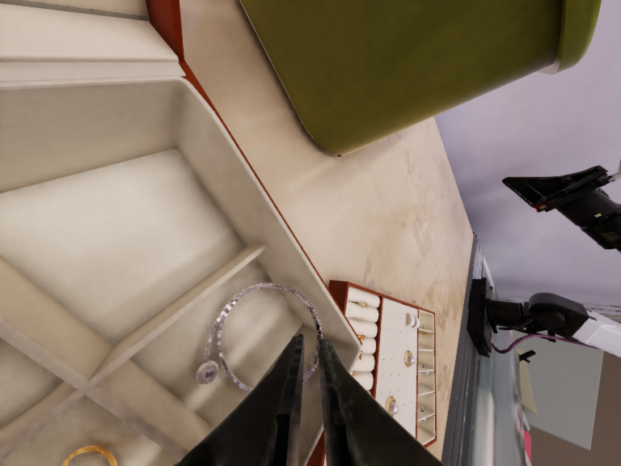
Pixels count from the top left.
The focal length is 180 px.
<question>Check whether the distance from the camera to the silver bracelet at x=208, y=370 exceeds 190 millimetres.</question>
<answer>no</answer>
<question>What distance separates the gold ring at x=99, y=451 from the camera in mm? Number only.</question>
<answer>80</answer>
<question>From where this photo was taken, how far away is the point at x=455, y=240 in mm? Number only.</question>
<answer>486</answer>
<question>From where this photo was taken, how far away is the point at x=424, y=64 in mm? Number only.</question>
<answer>104</answer>
